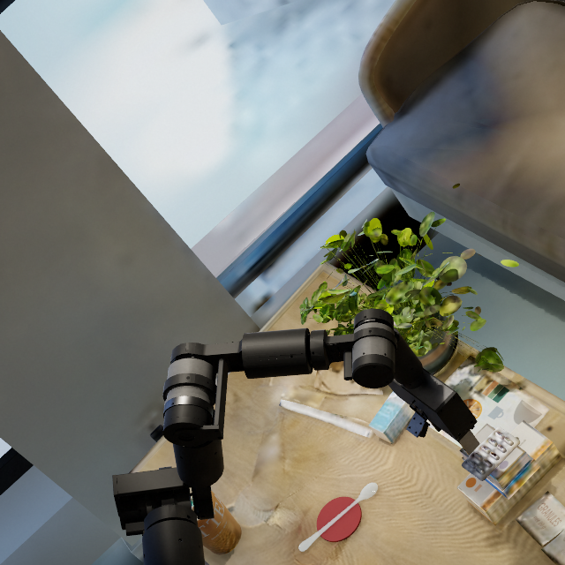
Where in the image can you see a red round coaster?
(346, 531)

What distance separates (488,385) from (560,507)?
29.6cm

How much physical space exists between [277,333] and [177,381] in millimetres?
159

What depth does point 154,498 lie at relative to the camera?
2.089 metres

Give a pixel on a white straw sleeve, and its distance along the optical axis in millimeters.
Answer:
(328, 418), 2508 millimeters

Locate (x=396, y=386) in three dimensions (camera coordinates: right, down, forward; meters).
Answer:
(0.175, 0.159, 2.035)

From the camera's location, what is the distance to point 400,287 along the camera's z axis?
2323mm

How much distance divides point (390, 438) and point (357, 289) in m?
0.279

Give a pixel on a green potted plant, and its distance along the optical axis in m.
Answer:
[424,321], 2.365 m

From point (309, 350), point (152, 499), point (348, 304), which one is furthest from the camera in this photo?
point (348, 304)

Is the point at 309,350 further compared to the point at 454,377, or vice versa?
the point at 454,377

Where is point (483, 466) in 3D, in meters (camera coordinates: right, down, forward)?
(0.324, 0.297, 2.145)

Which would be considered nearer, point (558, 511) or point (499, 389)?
point (558, 511)

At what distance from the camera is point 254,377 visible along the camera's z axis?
6.258ft

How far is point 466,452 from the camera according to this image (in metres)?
2.081

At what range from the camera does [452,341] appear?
2.438 meters

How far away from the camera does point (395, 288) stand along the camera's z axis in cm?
232.7

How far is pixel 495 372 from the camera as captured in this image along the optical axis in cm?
238.1

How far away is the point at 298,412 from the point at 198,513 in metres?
0.472

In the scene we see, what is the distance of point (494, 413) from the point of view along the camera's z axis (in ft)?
7.640
